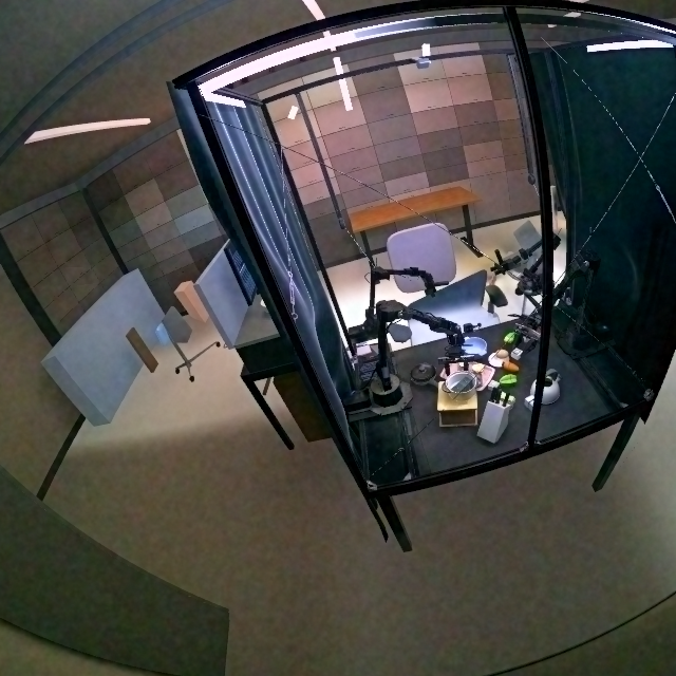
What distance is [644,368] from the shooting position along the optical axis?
3.265 ft

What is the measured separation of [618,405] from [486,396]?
56.6cm

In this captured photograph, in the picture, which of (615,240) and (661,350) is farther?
(615,240)

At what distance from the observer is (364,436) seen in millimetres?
1338

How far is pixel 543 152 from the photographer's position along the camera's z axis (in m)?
0.52

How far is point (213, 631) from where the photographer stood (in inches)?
49.05

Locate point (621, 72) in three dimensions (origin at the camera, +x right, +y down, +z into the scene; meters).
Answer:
(0.918, -0.860, 0.596)

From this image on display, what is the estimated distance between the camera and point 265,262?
2.128 ft

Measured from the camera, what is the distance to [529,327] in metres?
1.28

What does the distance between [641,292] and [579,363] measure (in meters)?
0.43

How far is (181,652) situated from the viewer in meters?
0.98

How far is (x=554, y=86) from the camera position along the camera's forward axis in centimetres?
95.6

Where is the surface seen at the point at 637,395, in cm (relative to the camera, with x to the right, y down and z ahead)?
(121.0, 23.3, 100.7)

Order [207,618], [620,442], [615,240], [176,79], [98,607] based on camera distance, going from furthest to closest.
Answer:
[207,618]
[620,442]
[615,240]
[98,607]
[176,79]

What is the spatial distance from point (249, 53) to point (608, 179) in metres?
1.31

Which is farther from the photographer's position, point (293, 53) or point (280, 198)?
point (280, 198)

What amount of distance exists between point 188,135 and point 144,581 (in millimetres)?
1576
